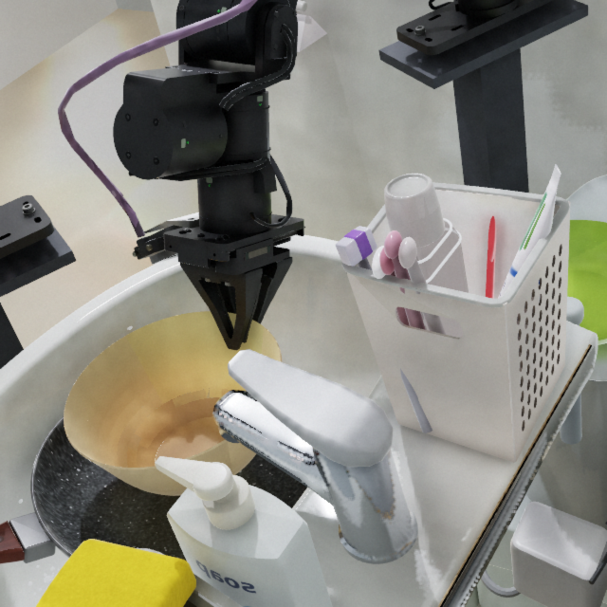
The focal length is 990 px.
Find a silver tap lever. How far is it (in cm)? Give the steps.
Position in the image: (344, 433)
Opposite edges: (227, 368), (390, 449)
Apparent size = √((390 − 227)² + (449 − 368)²) = 182 px
Physical size ≈ 10.8 cm
Depth = focal length × physical size ÷ apparent size = 990 × 10.8 ÷ 182 = 58.7 cm
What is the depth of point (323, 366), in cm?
89.2
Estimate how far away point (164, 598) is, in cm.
48.1
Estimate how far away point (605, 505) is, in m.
1.077
